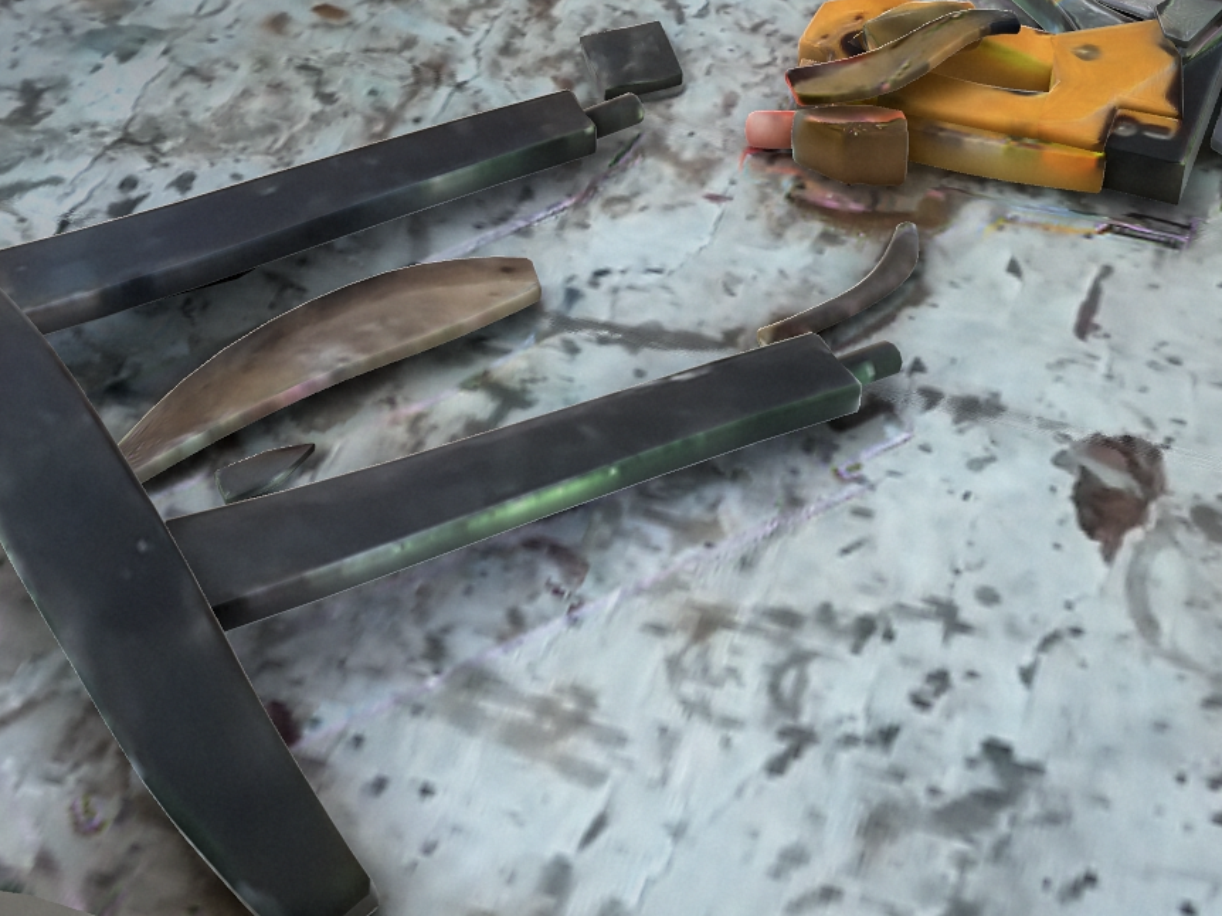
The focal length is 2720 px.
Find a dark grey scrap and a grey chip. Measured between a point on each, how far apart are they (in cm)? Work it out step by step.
Dark grey scrap: at (637, 54), depth ≈ 117.2 cm
Grey chip: at (240, 478), depth ≈ 100.5 cm
Difference in the image plane ≈ 23.4 cm
Depth difference = 117.2 - 100.5 = 16.7 cm
Straight-line distance = √(difference in the image plane² + depth difference²) = √(23.4² + 16.7²) = 28.7 cm
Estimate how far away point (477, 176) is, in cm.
109.7
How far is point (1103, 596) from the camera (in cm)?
95.8
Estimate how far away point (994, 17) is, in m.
1.122
